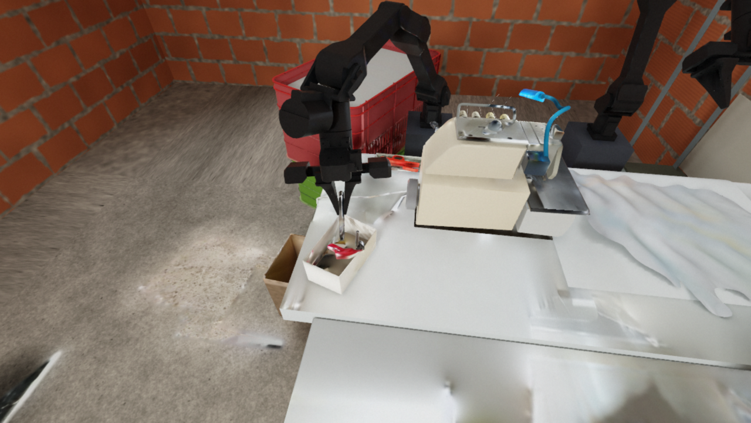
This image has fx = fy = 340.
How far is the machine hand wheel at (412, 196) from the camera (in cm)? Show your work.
Real span ~ 6.4 cm
Edge pixels: (411, 209), (414, 178)
Span in the image = sqrt((414 - 411)**2 + (209 - 178)**2) = 31 px
Depth = focal length * real span / span in the image = 340 * 6.4 / 31 = 70.2 cm
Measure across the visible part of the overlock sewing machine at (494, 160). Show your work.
Real span ~ 31.7 cm
Edge pixels: (421, 154), (567, 166)
Span in the image = sqrt((567 - 421)**2 + (166 - 154)**2) = 146 px
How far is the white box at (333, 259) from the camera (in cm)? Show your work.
Real span ~ 14.4 cm
Edge pixels: (317, 283), (361, 222)
Span in the image = sqrt((361 - 317)**2 + (283 - 222)**2) = 75 px
Depth = focal length * real span / span in the image = 340 * 14.4 / 75 = 65.3 cm
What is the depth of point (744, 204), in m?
0.782
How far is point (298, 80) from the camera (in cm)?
116.0
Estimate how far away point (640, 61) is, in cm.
84.9
